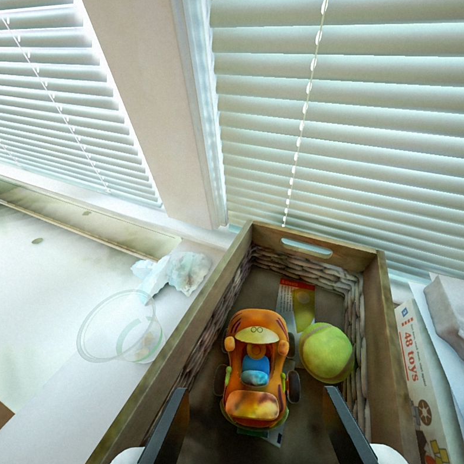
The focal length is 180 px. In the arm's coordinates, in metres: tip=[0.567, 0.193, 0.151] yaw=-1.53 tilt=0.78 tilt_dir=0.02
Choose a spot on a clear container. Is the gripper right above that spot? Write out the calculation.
Clear container: pixel (120, 335)
Spot straight below the gripper: (253, 395)
Gap right in the image ≈ -0.210 m
Gap up in the image ≈ 0.077 m
Image right, in the arm's axes = (cos(yaw), sin(yaw)) = (cos(-1.53), sin(-1.53)) = (0.041, -0.999)
Image up, in the arm's axes = (-sin(yaw), cos(yaw)) = (0.999, 0.041)
Move = gap right × image right + gap up × image up = -0.210 × (0.041, -0.999) + 0.077 × (0.999, 0.041) = (0.068, 0.213) m
Target = tip + move = (0.567, 0.193) + (0.068, 0.213) = (0.635, 0.406) m
Distance to move = √(0.068² + 0.213²) = 0.224 m
Lined up (within 0.02 m)? 0.224 ≥ 0.02, so no
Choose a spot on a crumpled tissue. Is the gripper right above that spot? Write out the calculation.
Crumpled tissue: pixel (175, 270)
Spot straight below the gripper: (253, 395)
Gap right in the image ≈ -0.163 m
Gap up in the image ≈ 0.206 m
Image right, in the arm's axes = (cos(yaw), sin(yaw)) = (cos(-1.53), sin(-1.53)) = (0.041, -0.999)
Image up, in the arm's axes = (-sin(yaw), cos(yaw)) = (0.999, 0.041)
Move = gap right × image right + gap up × image up = -0.163 × (0.041, -0.999) + 0.206 × (0.999, 0.041) = (0.199, 0.171) m
Target = tip + move = (0.567, 0.193) + (0.199, 0.171) = (0.766, 0.364) m
Distance to move = √(0.199² + 0.171²) = 0.262 m
Lined up (within 0.02 m)? 0.262 ≥ 0.02, so no
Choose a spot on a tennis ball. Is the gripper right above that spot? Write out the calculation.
Tennis ball: pixel (319, 355)
Spot straight below the gripper: (253, 395)
Gap right in the image ≈ 0.073 m
Gap up in the image ≈ 0.034 m
Image right, in the arm's axes = (cos(yaw), sin(yaw)) = (cos(-1.53), sin(-1.53)) = (0.041, -0.999)
Image up, in the arm's axes = (-sin(yaw), cos(yaw)) = (0.999, 0.041)
Move = gap right × image right + gap up × image up = 0.073 × (0.041, -0.999) + 0.034 × (0.999, 0.041) = (0.037, -0.072) m
Target = tip + move = (0.567, 0.193) + (0.037, -0.072) = (0.604, 0.121) m
Distance to move = √(0.037² + (-0.072)²) = 0.081 m
Lined up (within 0.02 m)? 0.081 ≥ 0.02, so no
